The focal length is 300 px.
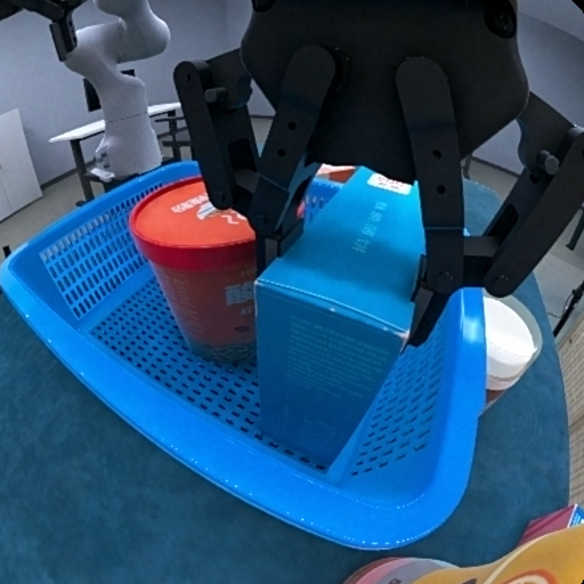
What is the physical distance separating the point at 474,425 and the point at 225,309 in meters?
0.154

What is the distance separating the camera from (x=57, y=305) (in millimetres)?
222

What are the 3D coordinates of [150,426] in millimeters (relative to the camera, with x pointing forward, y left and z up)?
(95, 52, -51)

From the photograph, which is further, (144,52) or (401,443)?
(144,52)

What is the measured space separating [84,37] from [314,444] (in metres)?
0.764

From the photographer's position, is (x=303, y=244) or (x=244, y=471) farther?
(x=303, y=244)

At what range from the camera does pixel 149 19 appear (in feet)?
1.263

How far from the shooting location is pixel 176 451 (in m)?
0.089

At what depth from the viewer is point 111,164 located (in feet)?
1.865

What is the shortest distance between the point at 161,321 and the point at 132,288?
70mm

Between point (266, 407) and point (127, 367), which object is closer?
point (266, 407)

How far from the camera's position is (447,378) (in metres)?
0.126

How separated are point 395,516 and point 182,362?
20.4 cm

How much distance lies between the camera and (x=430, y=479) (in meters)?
0.086

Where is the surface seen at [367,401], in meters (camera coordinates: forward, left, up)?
(0.114, -0.032, -0.044)

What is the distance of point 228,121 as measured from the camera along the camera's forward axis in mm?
94

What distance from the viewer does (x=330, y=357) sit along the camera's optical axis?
108 millimetres
